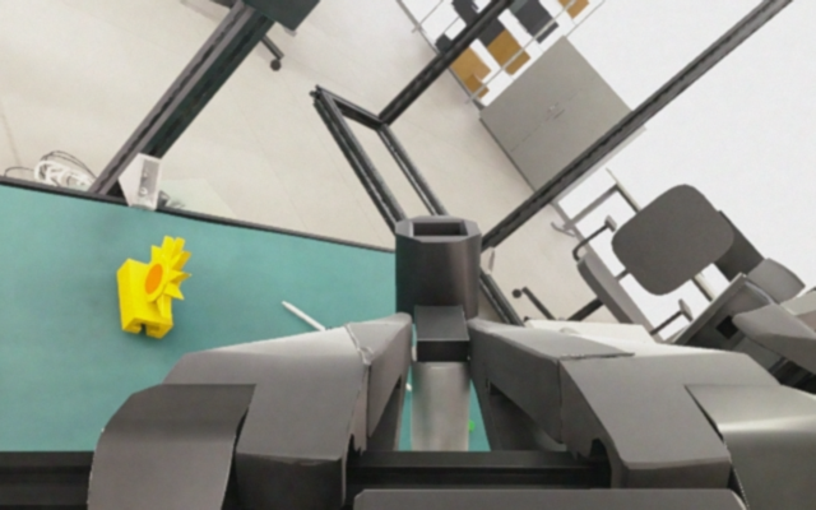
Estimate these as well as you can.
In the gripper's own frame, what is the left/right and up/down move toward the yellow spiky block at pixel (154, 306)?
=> 168 millimetres to the left / 104 millimetres down.
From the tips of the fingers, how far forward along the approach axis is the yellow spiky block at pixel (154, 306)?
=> 224 millimetres.
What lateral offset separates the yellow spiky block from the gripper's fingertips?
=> 168 millimetres to the left.
